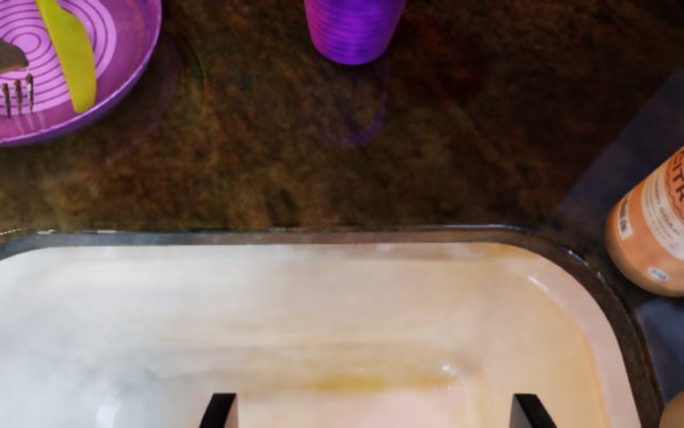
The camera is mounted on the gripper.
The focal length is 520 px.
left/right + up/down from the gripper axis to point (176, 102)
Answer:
left by 4.6 inches, up by 3.3 inches
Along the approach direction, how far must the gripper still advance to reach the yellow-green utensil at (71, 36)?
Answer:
approximately 8.1 inches
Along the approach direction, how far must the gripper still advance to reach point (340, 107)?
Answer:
approximately 8.0 inches
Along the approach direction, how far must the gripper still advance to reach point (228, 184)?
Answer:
approximately 6.2 inches
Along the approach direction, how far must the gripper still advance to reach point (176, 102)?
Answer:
approximately 7.7 inches
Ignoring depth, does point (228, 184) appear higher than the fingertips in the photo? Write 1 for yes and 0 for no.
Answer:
1
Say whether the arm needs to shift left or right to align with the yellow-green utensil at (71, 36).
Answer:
left
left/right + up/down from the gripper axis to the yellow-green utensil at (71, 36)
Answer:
left by 7.3 inches, up by 4.9 inches
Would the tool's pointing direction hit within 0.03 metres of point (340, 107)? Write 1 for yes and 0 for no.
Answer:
0
